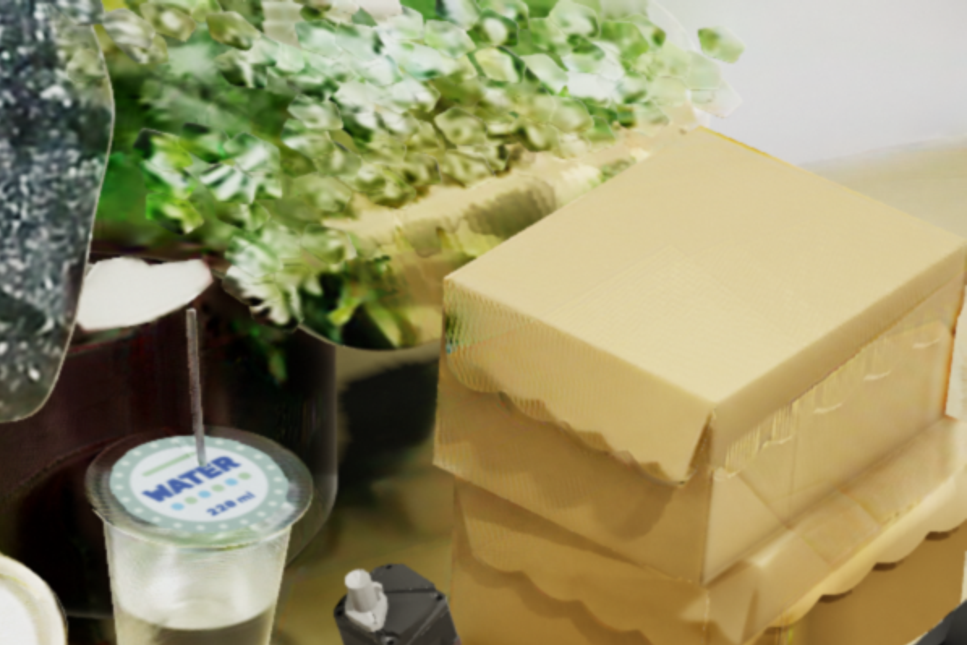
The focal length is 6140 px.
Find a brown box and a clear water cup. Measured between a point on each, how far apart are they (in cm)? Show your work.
Brown box: at (749, 299), depth ~ 198.6 cm
Clear water cup: at (177, 535), depth ~ 207.3 cm
Offset across the image ~ 19.9 cm
Depth offset = 207.3 - 198.6 = 8.7 cm
Distance = sqrt(offset across the image**2 + depth offset**2) = sqrt(19.9**2 + 8.7**2) = 21.7 cm
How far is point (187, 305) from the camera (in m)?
2.143
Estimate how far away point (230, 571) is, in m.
2.087
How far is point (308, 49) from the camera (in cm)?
210.1
